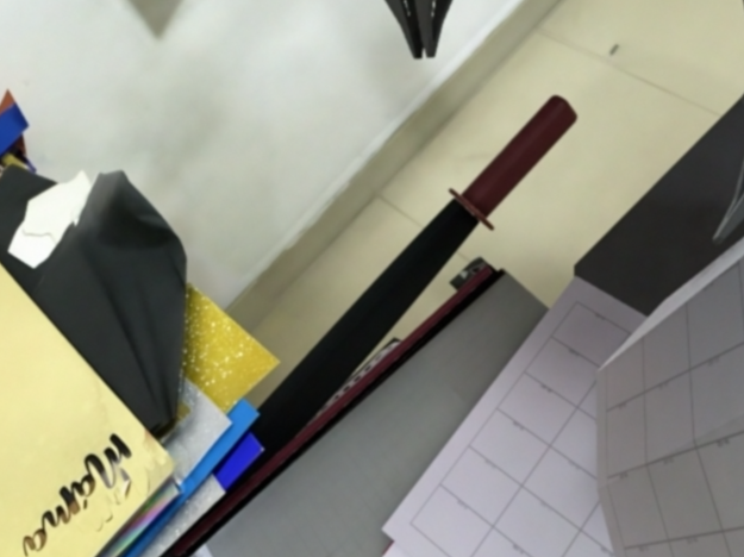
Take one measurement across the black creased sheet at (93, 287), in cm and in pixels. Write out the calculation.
Real span ~ 15.9 cm
Edge pixels: (52, 324), (168, 223)
Span in the image = sqrt((168 - 52)**2 + (324 - 223)**2) = 154 px
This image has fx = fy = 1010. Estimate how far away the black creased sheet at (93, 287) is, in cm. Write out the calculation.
Depth = focal length * real span / span in the image = 1010 * 15.9 / 154 = 104.3 cm
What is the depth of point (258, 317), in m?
2.017
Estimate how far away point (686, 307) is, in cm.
52.5
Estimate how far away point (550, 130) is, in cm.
91.9
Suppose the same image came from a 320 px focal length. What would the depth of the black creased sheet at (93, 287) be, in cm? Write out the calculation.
Depth = focal length * real span / span in the image = 320 * 15.9 / 154 = 33.0 cm
